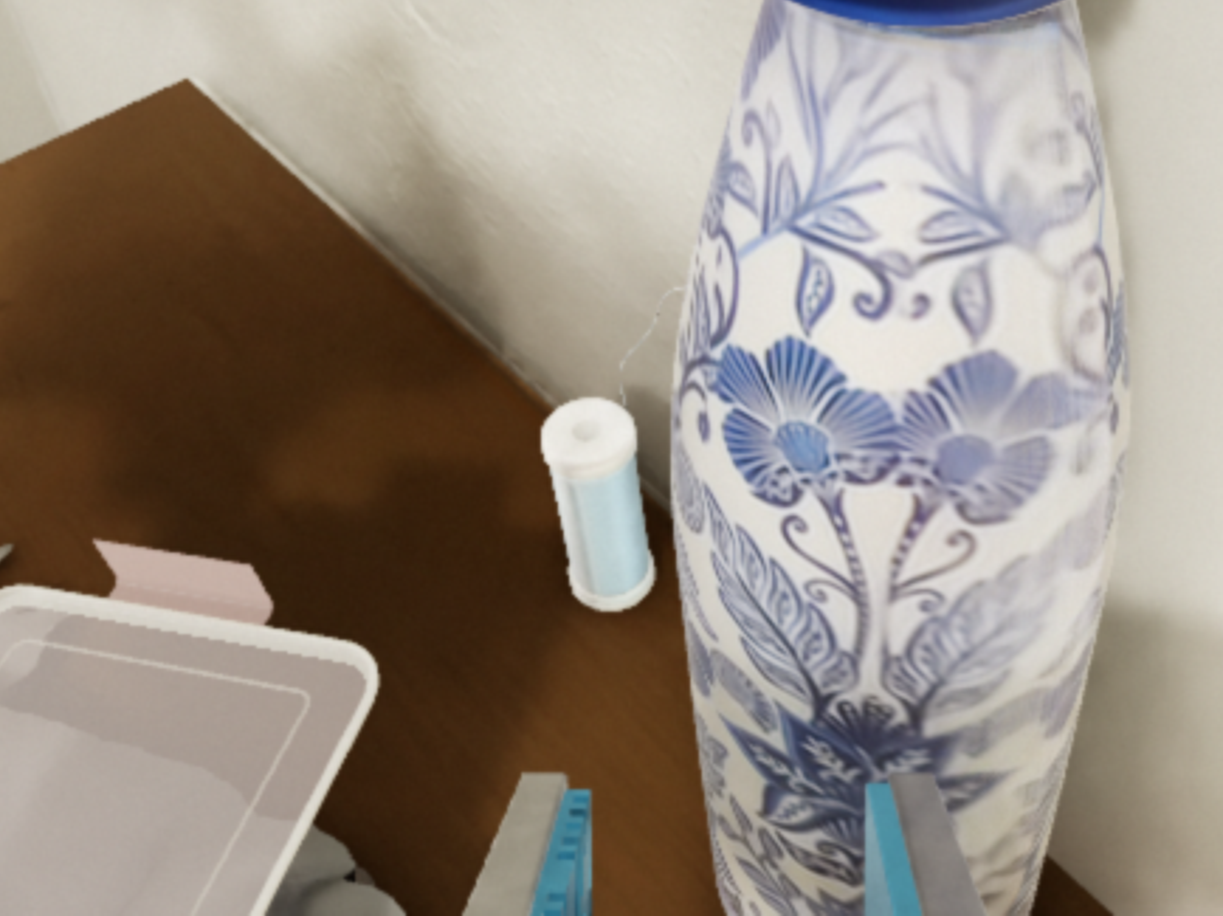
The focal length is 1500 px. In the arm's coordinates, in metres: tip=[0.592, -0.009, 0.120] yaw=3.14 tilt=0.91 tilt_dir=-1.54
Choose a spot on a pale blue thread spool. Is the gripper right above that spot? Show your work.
Pale blue thread spool: pixel (593, 494)
Spot straight below the gripper: below the picture
Error right in the picture ≈ -0.038 m
Error up in the picture ≈ 0.144 m
Picture right, in the arm's axes = (cos(yaw), sin(yaw)) = (cos(3.14), sin(3.14)) = (-1.000, 0.002)
Picture up, in the arm's axes = (-sin(yaw), cos(yaw)) = (-0.002, -1.000)
Move = error right × picture right + error up × picture up = -0.038 × (-1.000, 0.002) + 0.144 × (-0.002, -1.000) = (0.038, -0.144) m
Goal = tip + move = (0.592, -0.009) + (0.038, -0.144) = (0.630, -0.153) m
Distance to move = √(0.038² + (-0.144)²) = 0.149 m
Lined up (within 0.02 m)? 0.149 ≥ 0.02, so no
